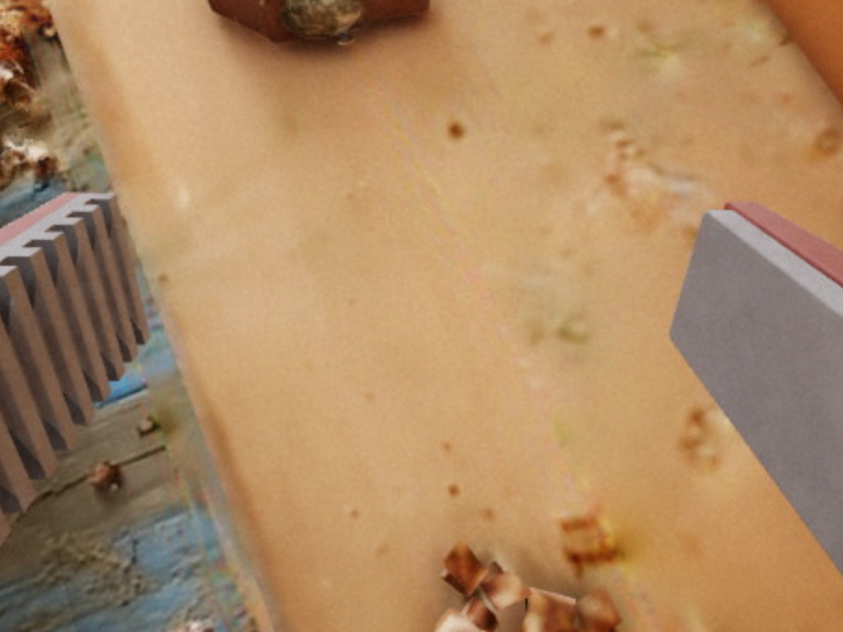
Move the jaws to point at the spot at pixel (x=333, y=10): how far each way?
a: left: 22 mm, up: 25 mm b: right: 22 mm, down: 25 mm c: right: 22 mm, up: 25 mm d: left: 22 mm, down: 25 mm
a
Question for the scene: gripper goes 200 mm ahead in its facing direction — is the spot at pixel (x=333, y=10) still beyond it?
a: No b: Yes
a
